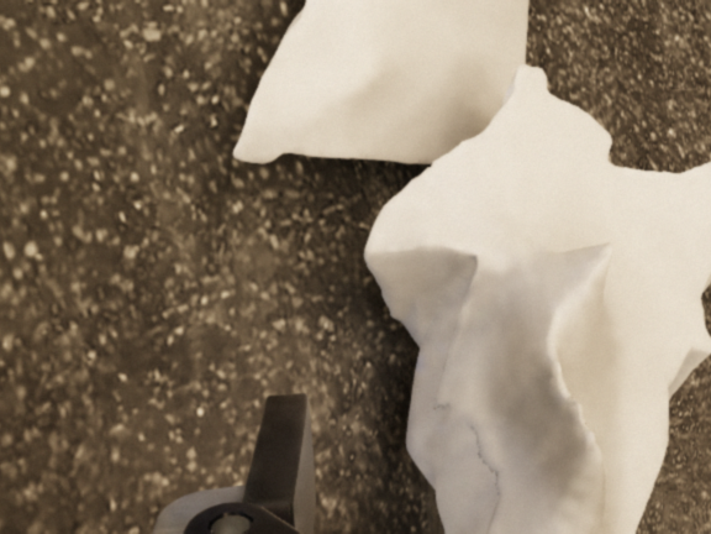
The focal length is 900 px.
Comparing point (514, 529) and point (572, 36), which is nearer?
point (514, 529)

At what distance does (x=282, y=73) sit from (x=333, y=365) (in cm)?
8.7

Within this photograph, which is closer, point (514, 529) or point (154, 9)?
point (514, 529)

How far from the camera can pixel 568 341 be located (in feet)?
0.550

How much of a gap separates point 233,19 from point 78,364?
0.095 metres

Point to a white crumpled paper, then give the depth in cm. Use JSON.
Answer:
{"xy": [564, 439], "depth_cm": 15.9}

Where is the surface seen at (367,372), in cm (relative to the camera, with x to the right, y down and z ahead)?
(0.3, 3.0, 25.8)

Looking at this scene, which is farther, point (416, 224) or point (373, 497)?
point (373, 497)

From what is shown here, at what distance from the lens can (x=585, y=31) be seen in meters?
0.321

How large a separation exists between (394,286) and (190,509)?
10.4 centimetres

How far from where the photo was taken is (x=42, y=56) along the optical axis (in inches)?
8.04

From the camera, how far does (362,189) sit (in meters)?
0.258

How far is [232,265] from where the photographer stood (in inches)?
9.13

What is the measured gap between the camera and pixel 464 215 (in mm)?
197

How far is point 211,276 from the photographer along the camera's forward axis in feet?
0.749

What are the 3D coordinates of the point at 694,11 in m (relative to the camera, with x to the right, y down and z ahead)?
(0.140, -0.105, 0.365)

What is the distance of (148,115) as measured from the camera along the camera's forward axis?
219 mm

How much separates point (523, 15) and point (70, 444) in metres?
0.165
